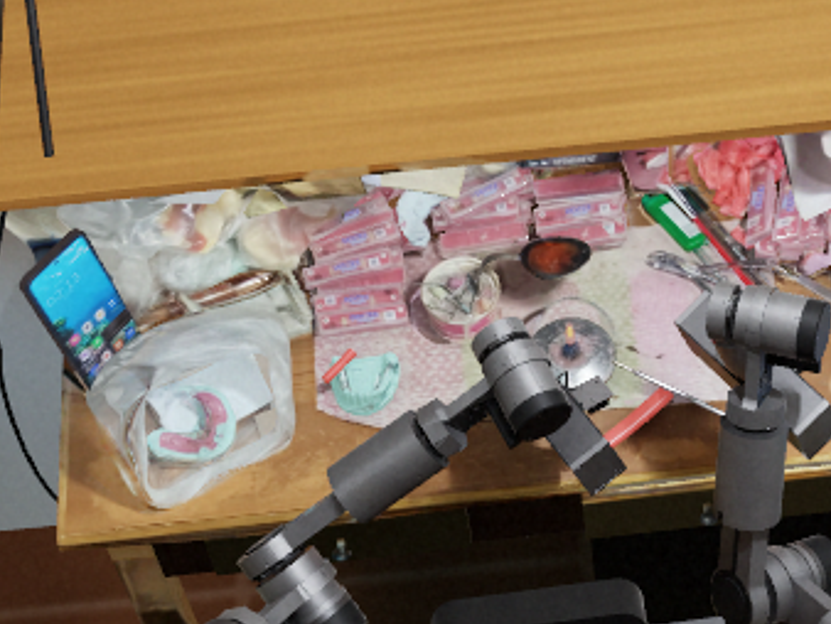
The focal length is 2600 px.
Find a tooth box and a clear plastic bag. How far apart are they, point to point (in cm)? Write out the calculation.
Tooth box: at (347, 266), depth ≈ 266.6 cm
Clear plastic bag: at (276, 428), depth ≈ 256.7 cm
Difference across the image ≈ 16.6 cm
Depth difference = 266.6 − 256.7 = 9.9 cm
Total distance = √(difference across the image² + depth difference²) = √(16.6² + 9.9²) = 19.3 cm
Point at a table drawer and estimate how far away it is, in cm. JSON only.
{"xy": [662, 509], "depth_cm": 259.1}
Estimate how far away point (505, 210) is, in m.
2.695
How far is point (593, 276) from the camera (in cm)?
267.4
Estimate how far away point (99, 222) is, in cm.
264.5
